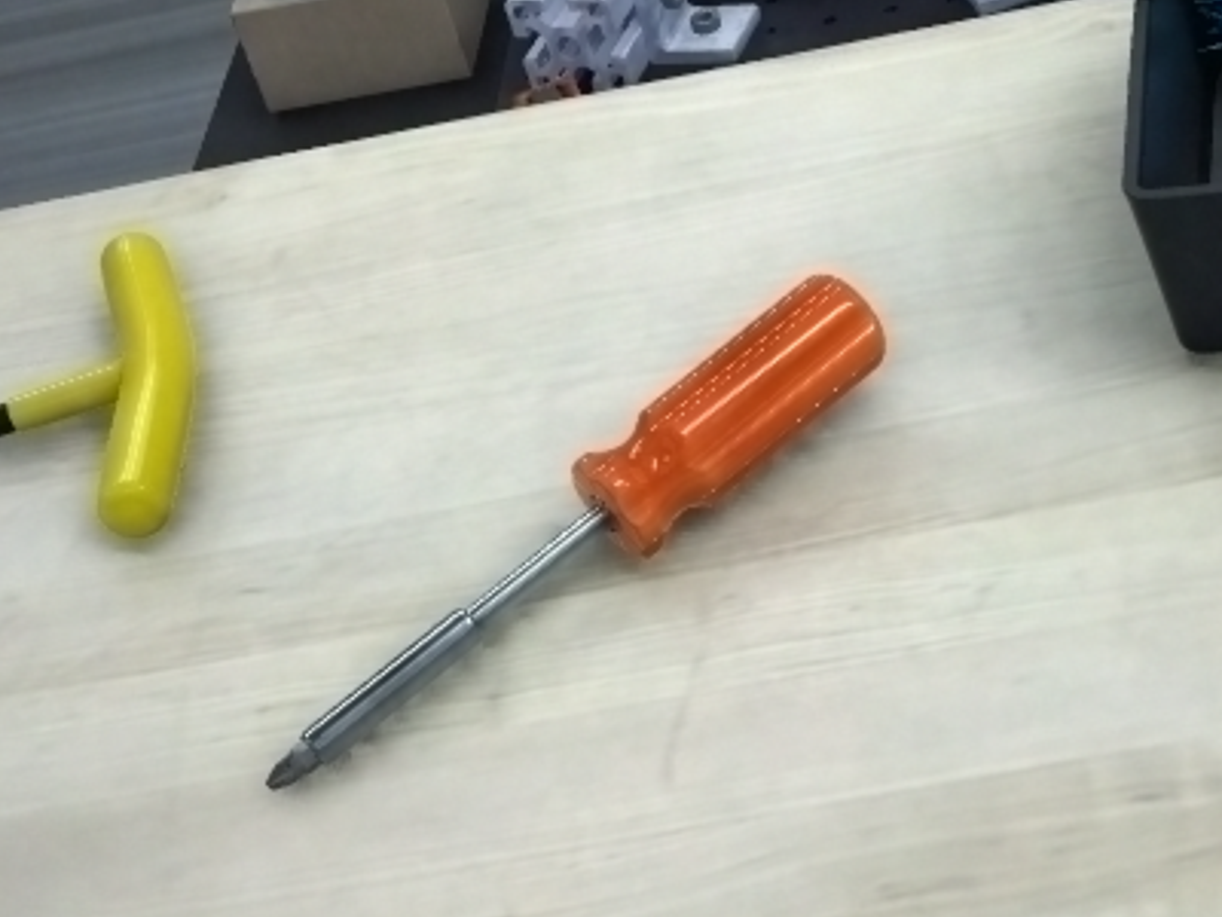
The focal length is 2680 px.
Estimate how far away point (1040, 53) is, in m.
0.81
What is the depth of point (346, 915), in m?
0.60
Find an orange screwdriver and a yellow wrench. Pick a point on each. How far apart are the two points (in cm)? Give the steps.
Orange screwdriver: pixel (740, 401), depth ≈ 66.5 cm
Yellow wrench: pixel (132, 502), depth ≈ 70.7 cm
Gap in the image plane ≈ 16.5 cm
Depth gap = 70.7 − 66.5 = 4.2 cm
Total distance = √(gap in the image plane² + depth gap²) = √(16.5² + 4.2²) = 17.0 cm
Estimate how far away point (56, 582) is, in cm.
71.1
